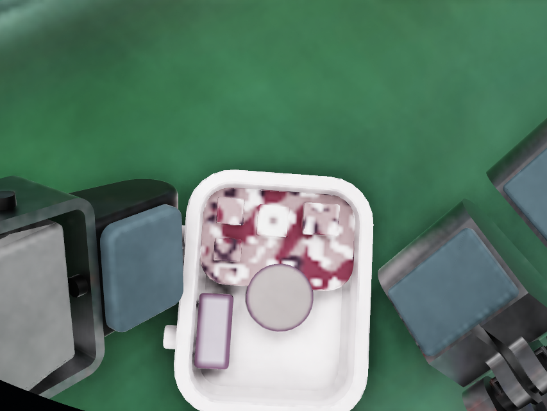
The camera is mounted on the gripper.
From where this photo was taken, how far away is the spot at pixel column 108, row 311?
Around 114 millimeters.
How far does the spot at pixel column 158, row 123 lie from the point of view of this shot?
Around 148 millimeters.
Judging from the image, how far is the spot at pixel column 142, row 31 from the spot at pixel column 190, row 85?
Around 18 millimeters.
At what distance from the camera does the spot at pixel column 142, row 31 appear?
Around 152 millimeters.
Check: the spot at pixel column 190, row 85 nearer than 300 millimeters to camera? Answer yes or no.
Yes.
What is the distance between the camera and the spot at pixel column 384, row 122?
Around 153 millimeters.
